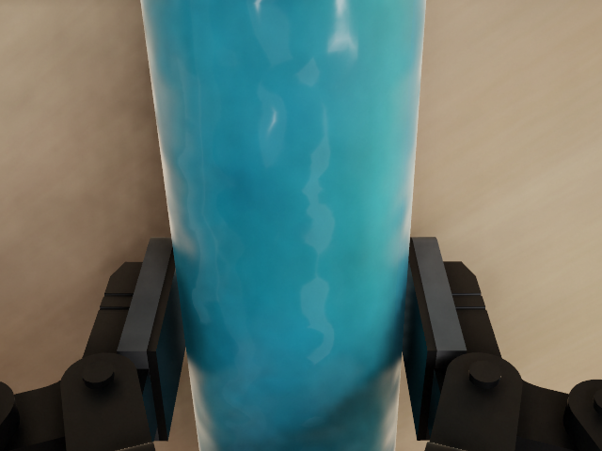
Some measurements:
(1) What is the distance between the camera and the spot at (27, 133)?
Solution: 0.191 m from the camera.
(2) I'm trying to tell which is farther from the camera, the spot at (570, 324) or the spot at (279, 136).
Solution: The spot at (570, 324), by depth.
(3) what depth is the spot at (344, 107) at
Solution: Around 0.115 m.
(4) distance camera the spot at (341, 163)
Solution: That's 0.120 m.
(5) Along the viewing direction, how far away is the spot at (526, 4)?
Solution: The depth is 0.173 m.
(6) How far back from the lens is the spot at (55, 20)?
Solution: Approximately 0.175 m.
